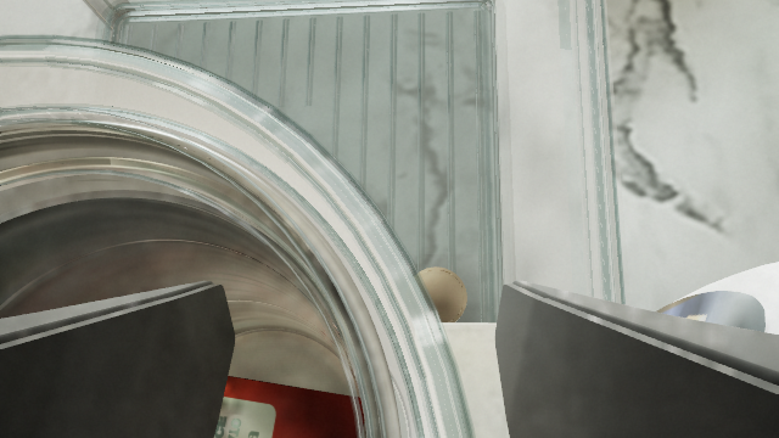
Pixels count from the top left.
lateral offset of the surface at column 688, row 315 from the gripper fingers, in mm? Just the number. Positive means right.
63
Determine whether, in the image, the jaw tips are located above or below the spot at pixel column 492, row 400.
above
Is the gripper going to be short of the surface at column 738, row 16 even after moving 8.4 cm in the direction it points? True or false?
true
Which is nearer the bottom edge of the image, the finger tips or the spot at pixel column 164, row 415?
the spot at pixel column 164, row 415
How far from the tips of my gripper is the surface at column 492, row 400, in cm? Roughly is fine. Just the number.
11
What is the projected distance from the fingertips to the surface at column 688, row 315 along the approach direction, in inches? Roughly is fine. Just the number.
1
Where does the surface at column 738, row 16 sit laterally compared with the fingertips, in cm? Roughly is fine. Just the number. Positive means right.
12
